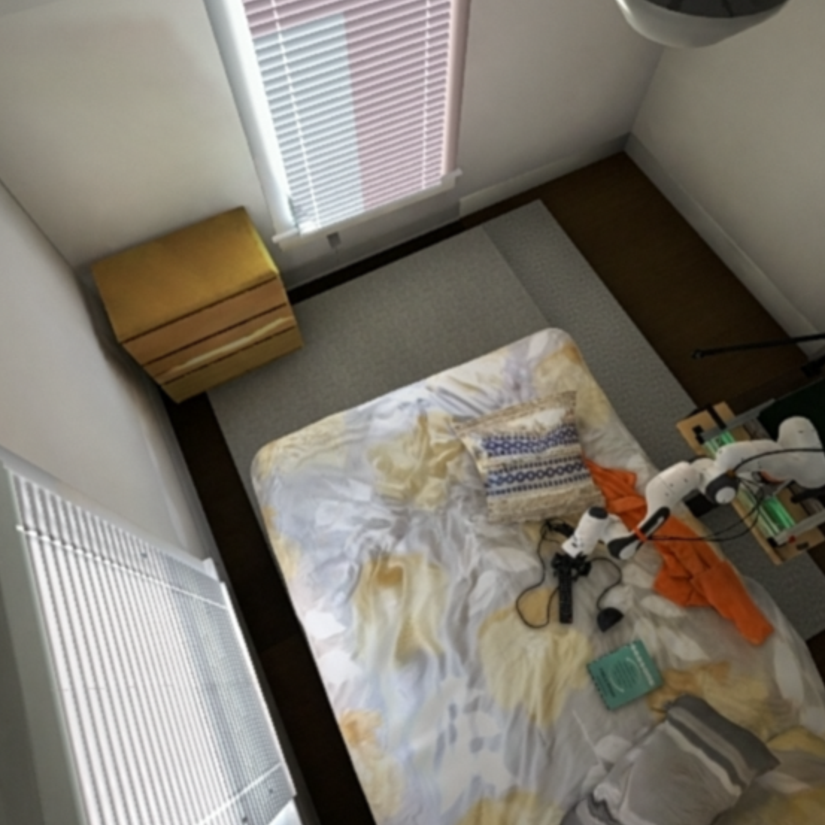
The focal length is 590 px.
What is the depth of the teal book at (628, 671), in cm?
227.0
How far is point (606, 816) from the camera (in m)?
1.88
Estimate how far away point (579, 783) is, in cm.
204.0
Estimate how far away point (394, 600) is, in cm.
229.3
